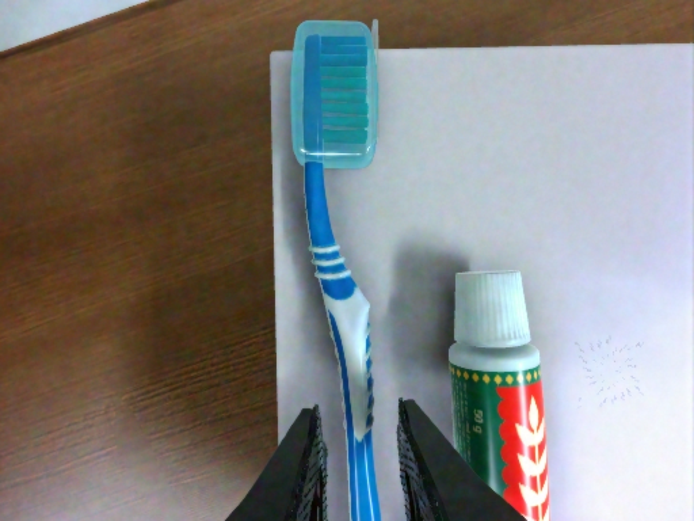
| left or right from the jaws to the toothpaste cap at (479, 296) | right |
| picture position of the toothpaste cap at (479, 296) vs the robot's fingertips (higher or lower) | higher |
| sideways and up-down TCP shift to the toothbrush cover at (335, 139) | 0.005 meters left / 0.062 meters up |
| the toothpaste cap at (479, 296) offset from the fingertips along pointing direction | 0.008 meters |
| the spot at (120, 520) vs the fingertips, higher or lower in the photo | lower |
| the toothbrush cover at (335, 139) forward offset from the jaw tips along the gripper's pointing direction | 0.028 meters |
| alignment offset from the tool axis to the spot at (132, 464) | 0.113 meters left / 0.104 meters down |
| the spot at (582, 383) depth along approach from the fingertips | 0.014 meters |
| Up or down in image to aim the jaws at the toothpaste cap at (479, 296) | up |
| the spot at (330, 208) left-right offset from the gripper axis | 0.007 meters left |
